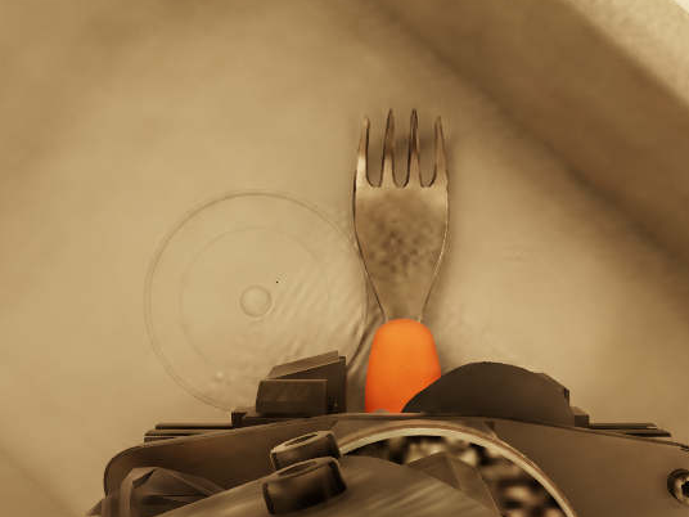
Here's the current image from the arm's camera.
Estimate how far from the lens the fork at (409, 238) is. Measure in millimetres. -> Approximately 200 mm
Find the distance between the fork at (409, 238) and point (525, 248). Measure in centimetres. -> Approximately 3.0 cm
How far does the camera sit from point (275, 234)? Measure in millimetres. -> Approximately 205 mm
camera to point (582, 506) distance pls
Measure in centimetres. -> Approximately 13.1 cm
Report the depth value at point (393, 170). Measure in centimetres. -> Approximately 20.1 cm
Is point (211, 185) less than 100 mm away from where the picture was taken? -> No
